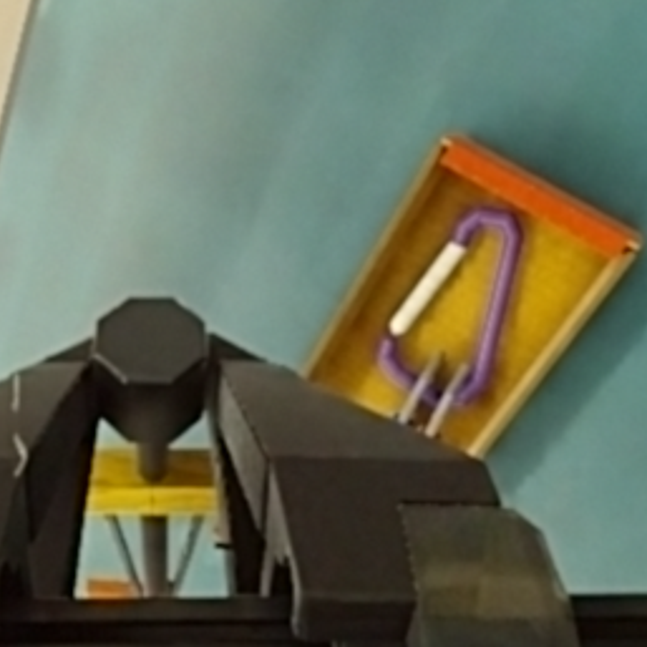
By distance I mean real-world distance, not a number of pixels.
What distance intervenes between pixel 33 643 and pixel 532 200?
0.277 metres

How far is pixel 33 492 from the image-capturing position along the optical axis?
9.3 cm

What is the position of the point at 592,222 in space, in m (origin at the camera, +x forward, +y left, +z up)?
(0.326, -0.089, 0.032)

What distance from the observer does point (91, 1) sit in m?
0.398

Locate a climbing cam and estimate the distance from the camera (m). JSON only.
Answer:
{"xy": [142, 376], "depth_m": 0.135}

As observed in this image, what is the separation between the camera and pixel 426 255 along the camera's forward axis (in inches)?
14.74

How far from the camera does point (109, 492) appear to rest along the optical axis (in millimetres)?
170

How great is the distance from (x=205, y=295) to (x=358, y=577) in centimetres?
33.6

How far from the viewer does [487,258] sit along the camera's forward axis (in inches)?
14.48

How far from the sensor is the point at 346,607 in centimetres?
8.0

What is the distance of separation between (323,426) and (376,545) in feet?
0.082

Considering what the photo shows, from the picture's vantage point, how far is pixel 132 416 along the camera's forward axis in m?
0.141

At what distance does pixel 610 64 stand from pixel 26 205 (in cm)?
26.7

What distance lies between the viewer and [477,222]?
14.14 inches

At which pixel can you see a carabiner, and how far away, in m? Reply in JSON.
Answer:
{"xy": [492, 318], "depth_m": 0.363}

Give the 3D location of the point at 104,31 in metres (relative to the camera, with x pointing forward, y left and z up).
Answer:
(0.399, 0.102, 0.131)
